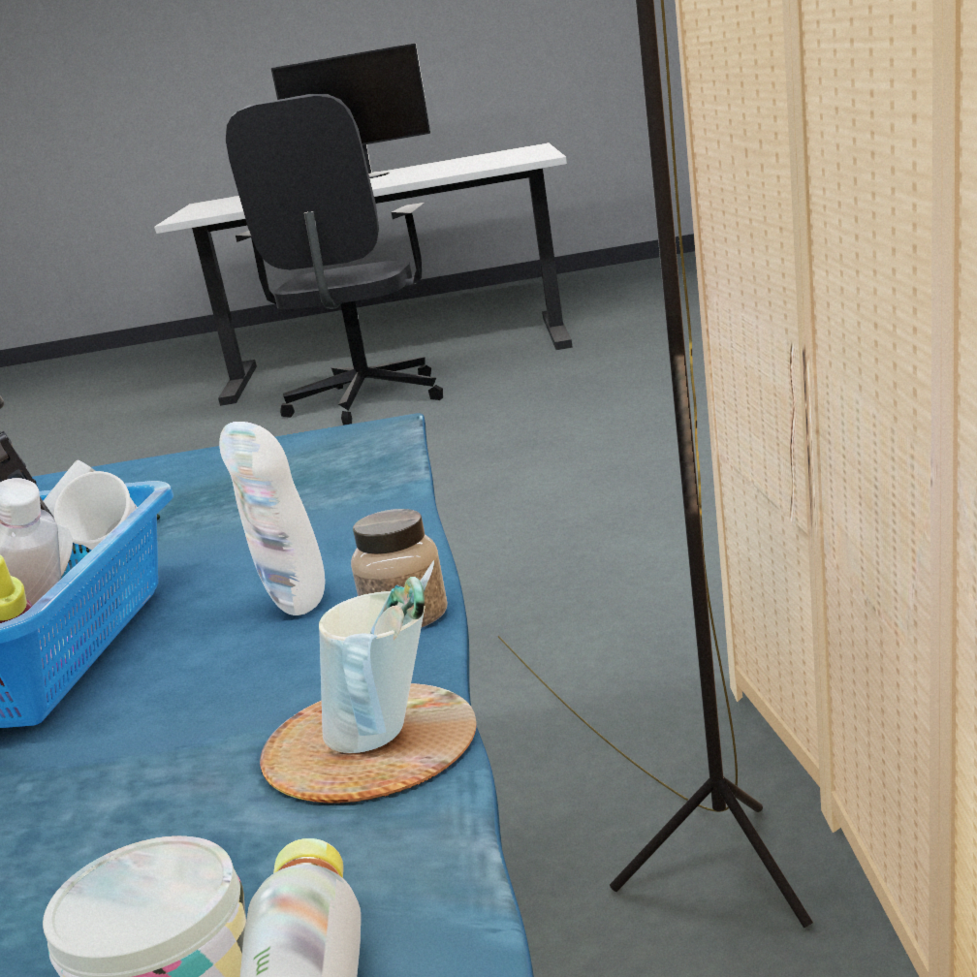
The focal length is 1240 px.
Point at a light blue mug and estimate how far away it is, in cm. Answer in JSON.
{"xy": [373, 678], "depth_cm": 87.6}
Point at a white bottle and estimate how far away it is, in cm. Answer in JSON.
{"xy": [301, 955], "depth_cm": 63.0}
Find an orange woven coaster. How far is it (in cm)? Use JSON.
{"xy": [299, 755], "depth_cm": 92.4}
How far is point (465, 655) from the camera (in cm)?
105.1
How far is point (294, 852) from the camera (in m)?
0.729
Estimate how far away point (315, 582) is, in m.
1.175
